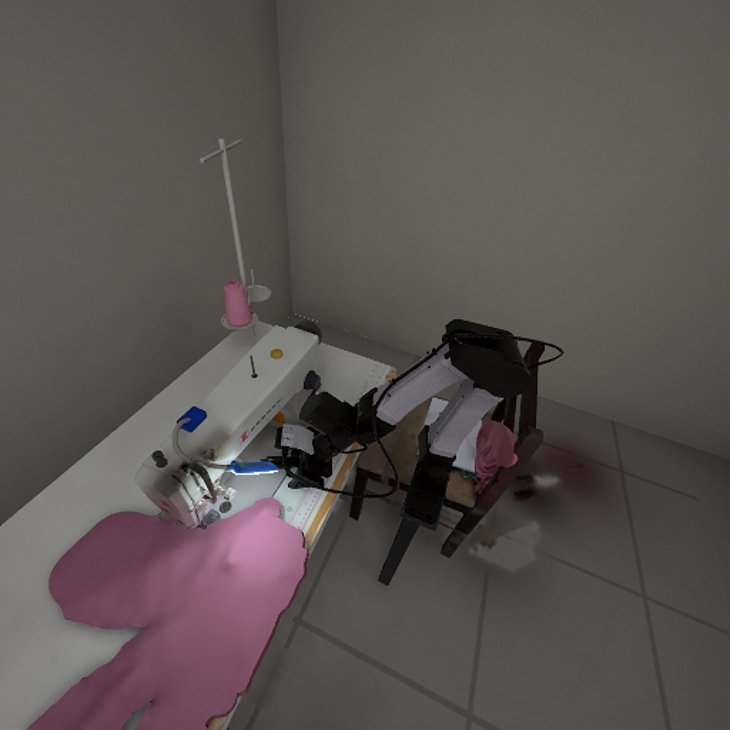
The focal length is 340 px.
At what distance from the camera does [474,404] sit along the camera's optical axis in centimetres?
56.7

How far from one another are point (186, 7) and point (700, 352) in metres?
2.488

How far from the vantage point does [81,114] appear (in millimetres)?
941

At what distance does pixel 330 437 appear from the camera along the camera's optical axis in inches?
26.63

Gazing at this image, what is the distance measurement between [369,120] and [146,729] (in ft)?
6.465

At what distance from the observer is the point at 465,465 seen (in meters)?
1.195

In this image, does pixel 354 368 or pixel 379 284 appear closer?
pixel 354 368

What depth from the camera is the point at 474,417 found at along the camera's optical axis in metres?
0.591

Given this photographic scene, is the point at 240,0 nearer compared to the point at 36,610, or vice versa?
the point at 36,610

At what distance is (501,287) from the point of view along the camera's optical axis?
1794mm

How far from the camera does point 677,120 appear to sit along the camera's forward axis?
3.935 ft

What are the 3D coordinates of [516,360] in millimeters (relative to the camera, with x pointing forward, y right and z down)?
(496, 221, -7)

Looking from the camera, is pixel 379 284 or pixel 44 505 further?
pixel 379 284

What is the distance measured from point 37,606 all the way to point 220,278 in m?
1.386

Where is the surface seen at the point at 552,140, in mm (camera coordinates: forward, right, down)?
(1359, 747, -895)

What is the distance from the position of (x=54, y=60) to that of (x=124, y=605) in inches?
49.27

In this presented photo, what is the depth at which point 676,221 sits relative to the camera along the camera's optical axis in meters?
1.366
